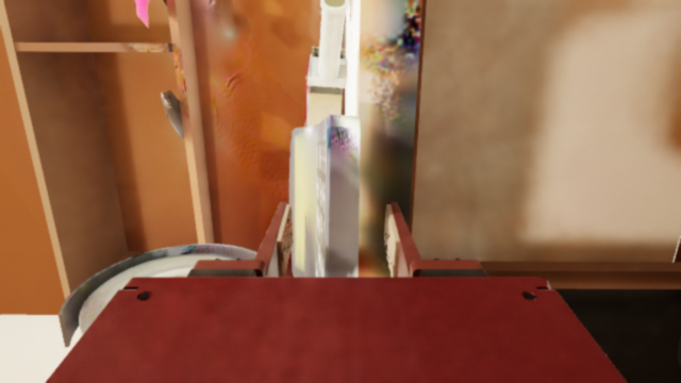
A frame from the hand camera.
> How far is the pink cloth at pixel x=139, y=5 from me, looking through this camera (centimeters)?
I'd estimate 78.3 centimeters.
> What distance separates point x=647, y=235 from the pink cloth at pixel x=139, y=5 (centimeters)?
The distance is about 135.2 centimeters.
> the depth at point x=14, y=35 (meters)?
The camera is 0.877 meters from point x=14, y=35.
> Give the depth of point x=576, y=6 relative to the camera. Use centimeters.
Maybe 95.6 centimeters.
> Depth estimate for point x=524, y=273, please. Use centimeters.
It's roughly 103.4 centimeters from the lens.
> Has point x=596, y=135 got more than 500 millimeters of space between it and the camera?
yep
